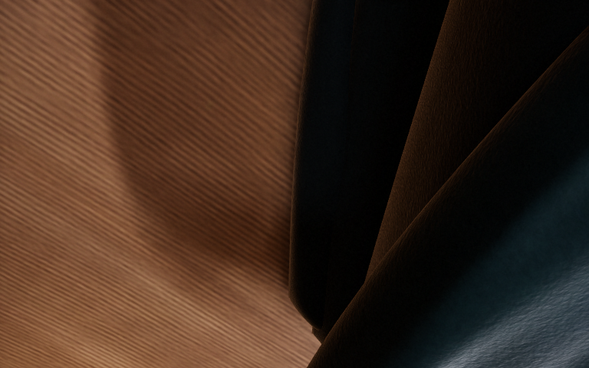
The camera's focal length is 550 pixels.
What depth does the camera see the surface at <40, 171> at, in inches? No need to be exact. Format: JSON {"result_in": 7}
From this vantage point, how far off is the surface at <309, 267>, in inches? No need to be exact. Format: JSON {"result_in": 7}
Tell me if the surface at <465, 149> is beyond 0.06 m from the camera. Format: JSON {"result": true}
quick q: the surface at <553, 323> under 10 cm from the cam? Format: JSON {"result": true}
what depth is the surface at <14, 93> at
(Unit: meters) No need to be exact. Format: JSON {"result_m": 0.16}
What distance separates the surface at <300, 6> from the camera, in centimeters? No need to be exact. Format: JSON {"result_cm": 15}
